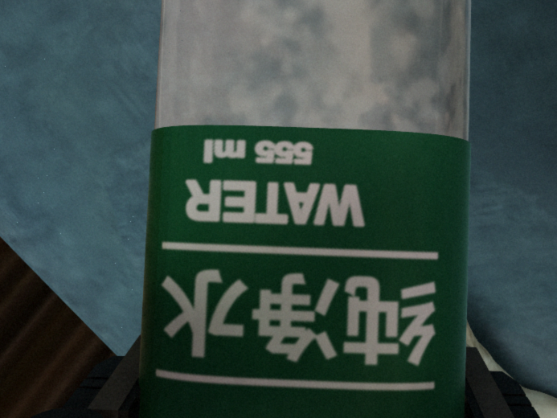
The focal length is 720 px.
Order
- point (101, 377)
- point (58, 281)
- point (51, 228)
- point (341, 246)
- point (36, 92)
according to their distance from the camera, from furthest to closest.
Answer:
point (58, 281) → point (51, 228) → point (36, 92) → point (101, 377) → point (341, 246)

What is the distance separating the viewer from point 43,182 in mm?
381

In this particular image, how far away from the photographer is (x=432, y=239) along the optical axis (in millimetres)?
116

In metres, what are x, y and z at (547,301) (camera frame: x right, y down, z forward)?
(0.107, 0.037, 0.284)

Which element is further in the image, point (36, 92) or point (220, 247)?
point (36, 92)

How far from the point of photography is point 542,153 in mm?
237

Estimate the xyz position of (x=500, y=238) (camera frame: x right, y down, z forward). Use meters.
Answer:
(0.084, 0.011, 0.272)

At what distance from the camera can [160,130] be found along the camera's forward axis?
0.124m

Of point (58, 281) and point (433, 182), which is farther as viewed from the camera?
point (58, 281)

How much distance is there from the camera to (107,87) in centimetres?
30.8

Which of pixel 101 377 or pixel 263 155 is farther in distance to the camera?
pixel 101 377

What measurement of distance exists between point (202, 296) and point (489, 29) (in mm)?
141

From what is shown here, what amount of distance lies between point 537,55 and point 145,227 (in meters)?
0.221

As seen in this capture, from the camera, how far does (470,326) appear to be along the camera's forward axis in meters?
0.316

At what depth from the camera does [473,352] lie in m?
0.144

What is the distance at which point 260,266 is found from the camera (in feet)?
0.380

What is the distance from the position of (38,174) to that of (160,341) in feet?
0.920

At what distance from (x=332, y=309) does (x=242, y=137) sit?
31mm

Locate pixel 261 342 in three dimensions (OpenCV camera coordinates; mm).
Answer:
(-3, 21, 115)

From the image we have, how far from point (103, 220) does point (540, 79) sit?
0.242 metres

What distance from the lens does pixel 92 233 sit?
397 millimetres

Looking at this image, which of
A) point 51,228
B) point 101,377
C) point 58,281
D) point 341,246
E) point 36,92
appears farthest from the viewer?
point 58,281

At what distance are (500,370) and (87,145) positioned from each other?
0.703 ft
